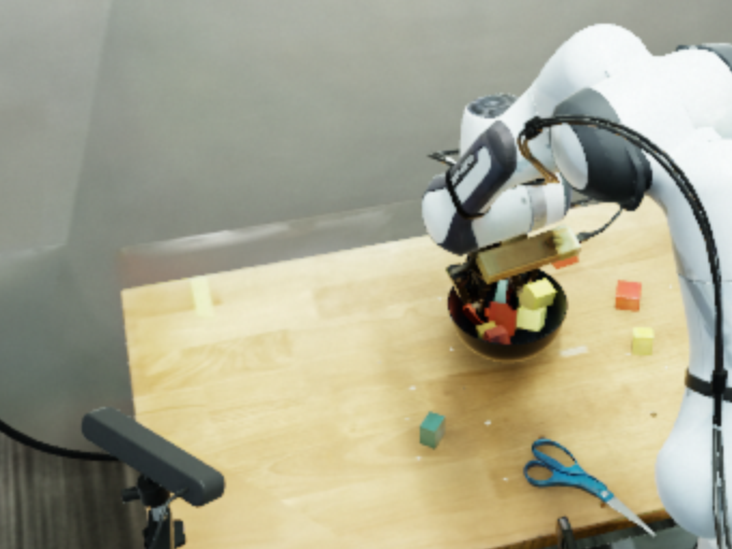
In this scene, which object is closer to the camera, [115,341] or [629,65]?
[629,65]

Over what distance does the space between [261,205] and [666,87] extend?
129.2 cm

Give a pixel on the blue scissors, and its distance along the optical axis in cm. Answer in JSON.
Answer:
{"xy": [580, 481], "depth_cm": 172.8}

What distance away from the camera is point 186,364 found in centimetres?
193.5

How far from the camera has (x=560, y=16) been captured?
2.240 meters

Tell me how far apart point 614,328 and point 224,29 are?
31.10 inches

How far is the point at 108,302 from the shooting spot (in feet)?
8.130

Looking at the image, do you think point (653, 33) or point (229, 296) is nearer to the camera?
point (229, 296)

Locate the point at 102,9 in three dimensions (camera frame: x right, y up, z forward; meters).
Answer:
(-0.414, 0.416, 2.103)

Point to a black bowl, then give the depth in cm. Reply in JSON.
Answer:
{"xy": [535, 341], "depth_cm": 184.1}

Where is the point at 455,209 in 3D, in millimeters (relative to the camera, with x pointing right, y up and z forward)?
(103, 74, 1534)

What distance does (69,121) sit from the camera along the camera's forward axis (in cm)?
222.3

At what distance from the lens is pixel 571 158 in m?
1.193

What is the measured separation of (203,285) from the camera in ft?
6.759

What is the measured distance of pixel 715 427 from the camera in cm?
119.4

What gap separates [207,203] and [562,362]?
775mm

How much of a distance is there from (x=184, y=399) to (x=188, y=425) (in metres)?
0.049

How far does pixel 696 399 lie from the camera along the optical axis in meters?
1.214

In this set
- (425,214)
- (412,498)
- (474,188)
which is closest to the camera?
(474,188)
